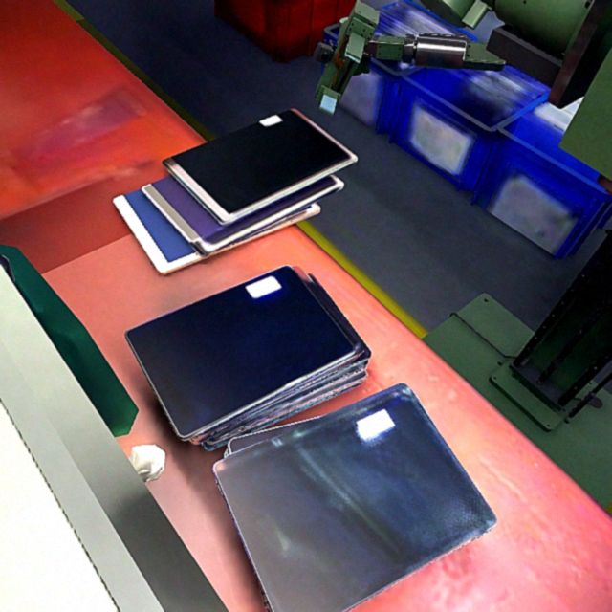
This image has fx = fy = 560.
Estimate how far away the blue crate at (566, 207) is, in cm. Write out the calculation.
Actual size ≈ 52.8 cm
Edge pixels: (497, 125), (574, 256)
Apparent size = √((574 - 497)² + (256 - 125)²) = 152 px
Distance = focal length × actual size / apparent size = 560 × 52.8 / 152 = 194.5 cm
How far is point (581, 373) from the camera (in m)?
1.15
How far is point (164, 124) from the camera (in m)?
1.06
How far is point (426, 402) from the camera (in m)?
0.75
